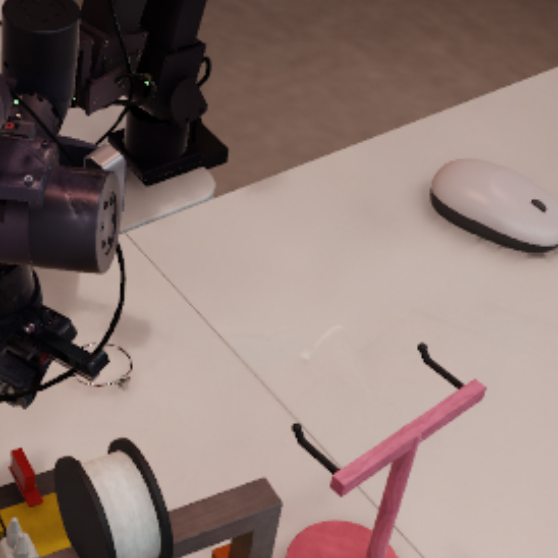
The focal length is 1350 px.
Seen from the camera, the white mouse near (532, 218) lies at a depth of 126.8 cm.
From the viewpoint of this photo, pixel (94, 453) is 104.1 cm away.
Straight-line distance, pixel (153, 113) to the white mouse near (532, 218): 36.0 cm.
In this image, the depth of pixel (70, 361) is roughly 84.6 cm.
Along the camera's viewing axis, pixel (153, 113) is 121.0 cm out.
As the crow flies, pixel (70, 361) to pixel (131, 345) is 28.5 cm.
The depth of pixel (113, 306) is 116.1 cm.
